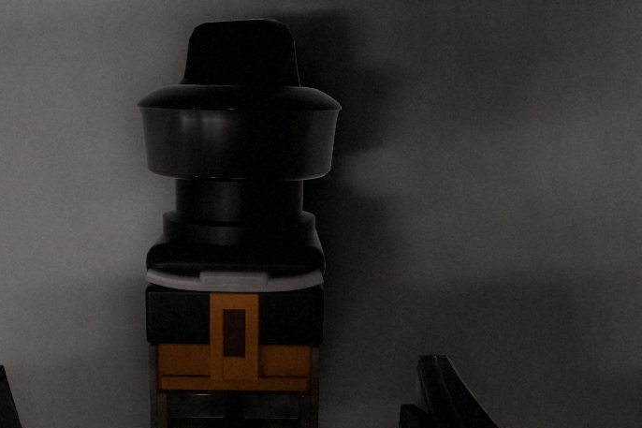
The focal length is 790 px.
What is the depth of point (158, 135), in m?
0.121
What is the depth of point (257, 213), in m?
0.124
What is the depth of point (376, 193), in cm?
15.1
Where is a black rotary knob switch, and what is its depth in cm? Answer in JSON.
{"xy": [240, 371], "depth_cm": 12.4}
